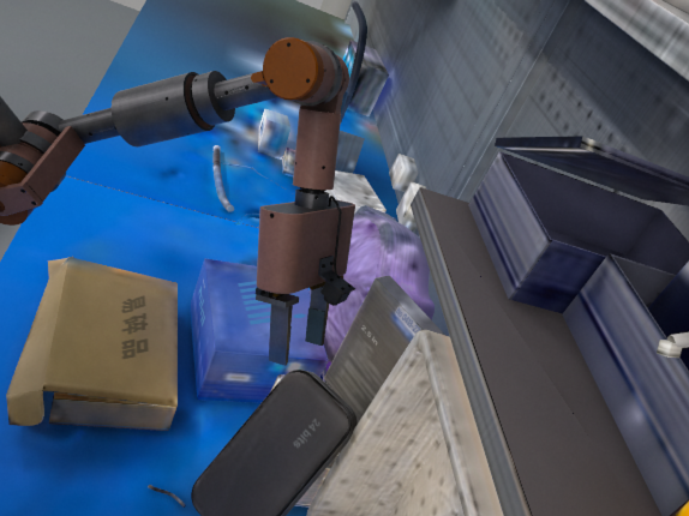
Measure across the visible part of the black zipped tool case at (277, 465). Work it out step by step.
Physical span: about 10.8 cm
Opposite edges: (237, 431), (307, 490)
Apparent span = sqrt((307 - 237)^2 + (490 - 431)^2) = 92 px
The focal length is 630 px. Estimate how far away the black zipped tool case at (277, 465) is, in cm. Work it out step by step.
Depth = focal length * physical span / apparent span = 630 * 10.8 / 92 = 74.0 cm
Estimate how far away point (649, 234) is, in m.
0.666
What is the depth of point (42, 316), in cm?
84.4
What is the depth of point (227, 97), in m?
0.630
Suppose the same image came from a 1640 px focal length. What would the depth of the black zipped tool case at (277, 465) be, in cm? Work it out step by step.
Depth = focal length * physical span / apparent span = 1640 * 10.8 / 92 = 192.5 cm
